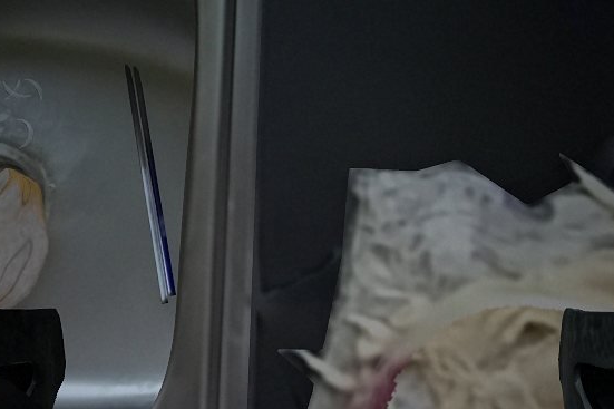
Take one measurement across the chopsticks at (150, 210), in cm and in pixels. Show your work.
Actual size ≈ 21.2 cm
Opposite edges: (127, 64), (165, 302)
Size in pixels = √((165 − 127)² + (302 − 64)²) = 241 px
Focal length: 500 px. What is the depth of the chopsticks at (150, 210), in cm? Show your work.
Distance = focal length × actual size / size in pixels = 500 × 21.2 / 241 = 44.0 cm
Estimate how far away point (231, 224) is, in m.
0.22
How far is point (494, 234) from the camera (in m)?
0.21
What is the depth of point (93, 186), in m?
0.43
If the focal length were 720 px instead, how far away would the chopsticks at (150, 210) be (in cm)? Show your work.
Distance = focal length × actual size / size in pixels = 720 × 21.2 / 241 = 63.3 cm
